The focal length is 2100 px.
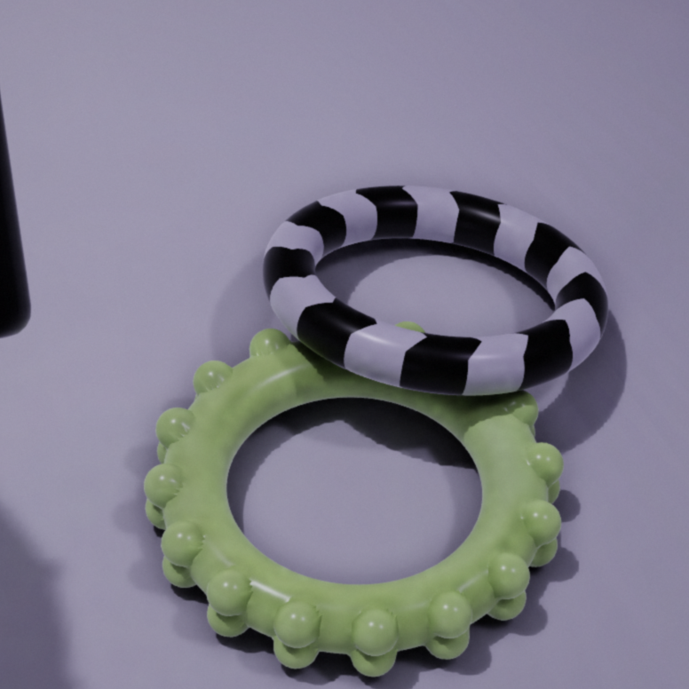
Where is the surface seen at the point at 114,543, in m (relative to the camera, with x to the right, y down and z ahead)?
(-0.037, 0.032, 0.340)

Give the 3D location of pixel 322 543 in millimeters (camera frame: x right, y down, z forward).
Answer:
(-4, 32, 341)

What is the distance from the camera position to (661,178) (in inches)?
15.79

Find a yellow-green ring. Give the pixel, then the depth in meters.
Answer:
(385, 619), 0.316 meters

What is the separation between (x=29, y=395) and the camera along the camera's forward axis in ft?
1.182

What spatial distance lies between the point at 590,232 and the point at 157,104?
89 mm

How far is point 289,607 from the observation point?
12.46 inches

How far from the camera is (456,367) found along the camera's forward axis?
33.7 cm

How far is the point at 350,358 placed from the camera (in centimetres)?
34.0

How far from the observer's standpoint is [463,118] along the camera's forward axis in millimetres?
411

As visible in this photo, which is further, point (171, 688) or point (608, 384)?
point (608, 384)

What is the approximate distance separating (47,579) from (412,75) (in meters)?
0.138

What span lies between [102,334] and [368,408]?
4.9 cm

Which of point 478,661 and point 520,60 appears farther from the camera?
point 520,60

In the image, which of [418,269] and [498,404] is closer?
[498,404]

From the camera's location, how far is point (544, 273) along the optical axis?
1.214 ft

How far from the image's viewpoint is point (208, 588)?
1.052 ft

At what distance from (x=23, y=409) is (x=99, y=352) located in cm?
1.8
